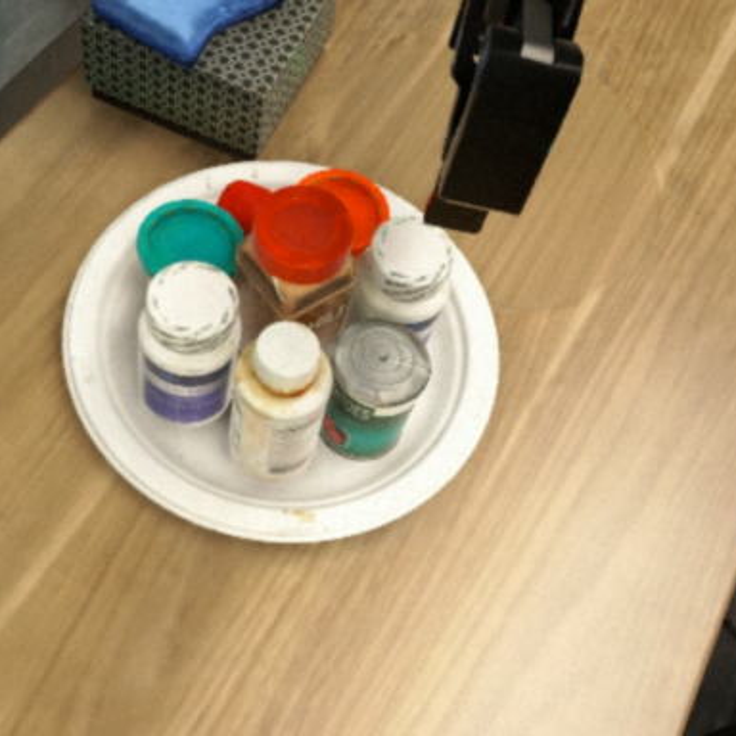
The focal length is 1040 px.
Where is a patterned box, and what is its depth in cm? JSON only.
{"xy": [240, 75], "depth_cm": 54.1}
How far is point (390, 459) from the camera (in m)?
0.510
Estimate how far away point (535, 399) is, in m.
0.542
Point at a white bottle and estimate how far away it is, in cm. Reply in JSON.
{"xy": [169, 378], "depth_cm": 45.8}
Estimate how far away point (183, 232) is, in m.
0.497
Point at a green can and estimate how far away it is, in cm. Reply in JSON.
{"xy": [390, 361], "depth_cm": 46.3}
